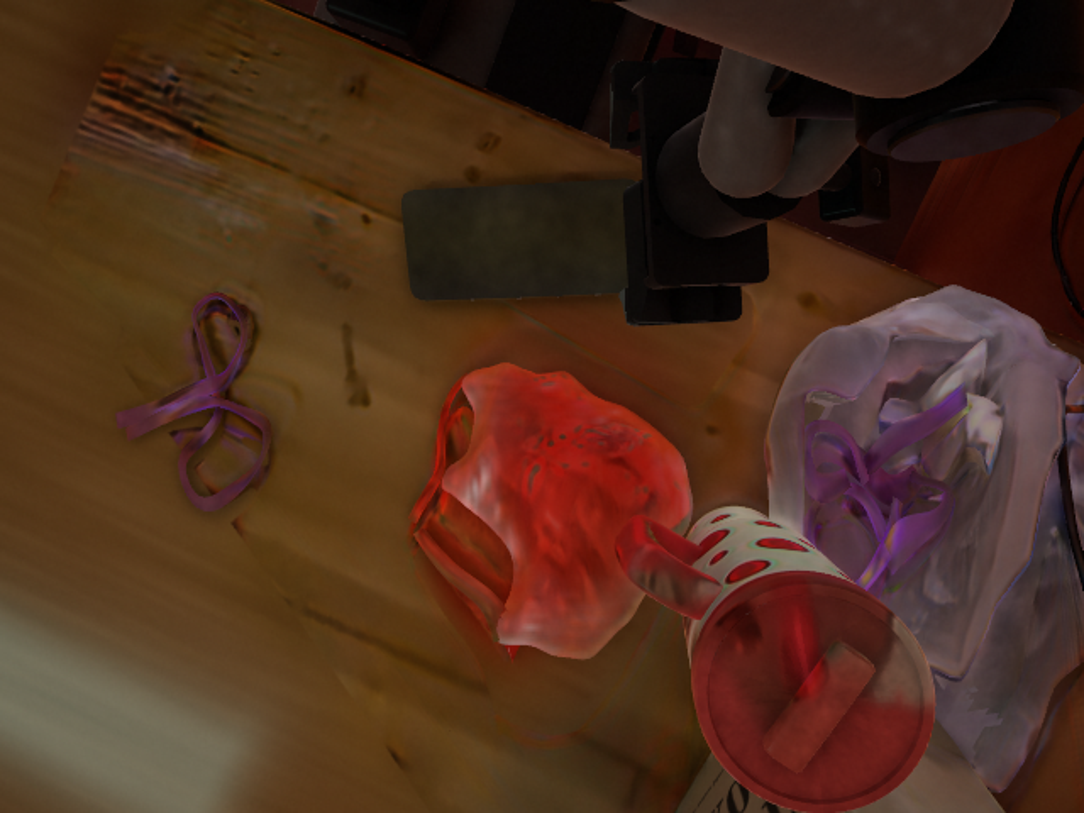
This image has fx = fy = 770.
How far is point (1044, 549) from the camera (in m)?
0.470
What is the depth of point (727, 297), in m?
0.419
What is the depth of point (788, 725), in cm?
31.8
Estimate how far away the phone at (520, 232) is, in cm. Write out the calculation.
Physical span ~ 7.9 cm
Opposite edges: (518, 184), (524, 298)
Span in pixels = sqrt((524 - 518)**2 + (298 - 184)**2) = 114 px
Distance = focal length * physical span / span in pixels = 770 * 7.9 / 114 = 53.4 cm
